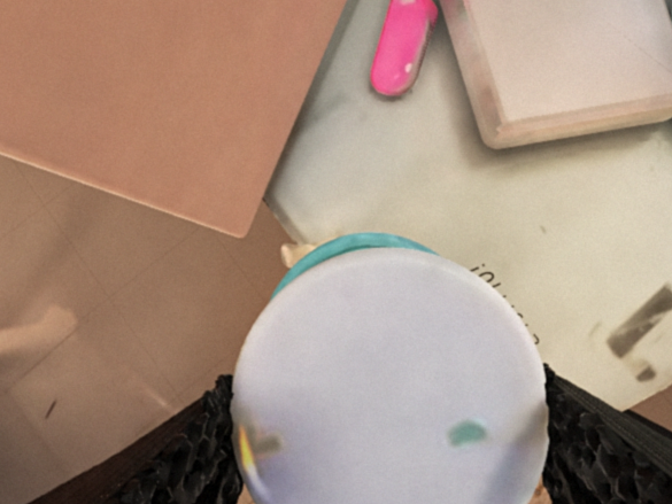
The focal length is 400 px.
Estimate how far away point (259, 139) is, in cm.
16.0
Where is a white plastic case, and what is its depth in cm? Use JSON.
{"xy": [543, 61], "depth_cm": 17.2}
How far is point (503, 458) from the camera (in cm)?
8.1
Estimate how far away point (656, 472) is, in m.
0.052
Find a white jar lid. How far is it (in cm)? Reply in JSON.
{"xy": [337, 431], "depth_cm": 8.2}
